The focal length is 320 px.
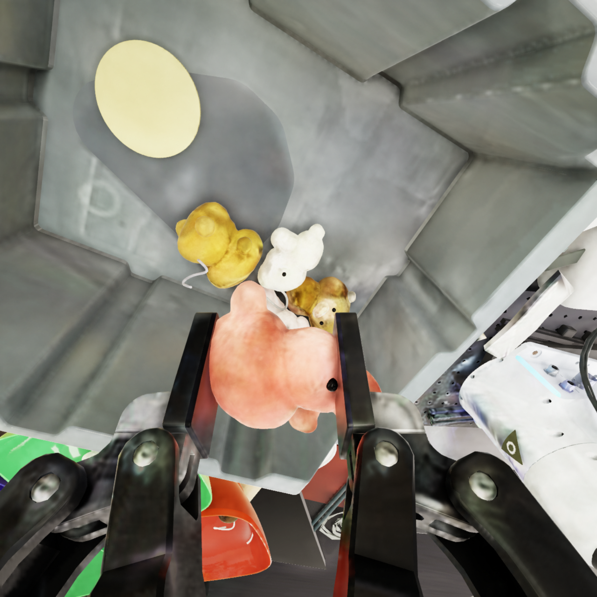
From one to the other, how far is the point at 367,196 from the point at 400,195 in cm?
2.9

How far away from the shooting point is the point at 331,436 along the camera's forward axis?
25.5 cm

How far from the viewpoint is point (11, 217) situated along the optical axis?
0.796 ft

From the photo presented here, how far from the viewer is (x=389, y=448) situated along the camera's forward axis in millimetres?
69

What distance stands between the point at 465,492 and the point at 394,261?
0.26 metres

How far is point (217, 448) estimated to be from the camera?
0.20 metres

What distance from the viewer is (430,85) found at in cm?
19.4

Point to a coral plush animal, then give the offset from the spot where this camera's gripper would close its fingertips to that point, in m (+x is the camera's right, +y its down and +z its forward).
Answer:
(245, 365), offset (-0.008, 0.008, -0.023)

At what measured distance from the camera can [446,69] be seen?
0.563 feet

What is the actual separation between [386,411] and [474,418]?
1.778 ft

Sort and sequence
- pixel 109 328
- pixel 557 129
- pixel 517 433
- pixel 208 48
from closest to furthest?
pixel 557 129 < pixel 208 48 < pixel 109 328 < pixel 517 433

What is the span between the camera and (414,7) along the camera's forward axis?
0.11m

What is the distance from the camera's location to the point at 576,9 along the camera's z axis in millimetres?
93

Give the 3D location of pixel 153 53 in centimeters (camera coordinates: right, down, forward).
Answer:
(-9.7, -16.3, 21.4)

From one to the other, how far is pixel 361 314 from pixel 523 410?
0.29 meters

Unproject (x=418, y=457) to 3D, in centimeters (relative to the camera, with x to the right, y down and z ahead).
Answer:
(2.7, 3.6, 7.3)

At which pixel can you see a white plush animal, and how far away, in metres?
(294, 266), 0.263 metres

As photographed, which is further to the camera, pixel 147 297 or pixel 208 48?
pixel 147 297

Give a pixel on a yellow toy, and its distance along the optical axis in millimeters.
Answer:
(226, 244), 258 millimeters

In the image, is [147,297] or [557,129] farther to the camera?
[147,297]
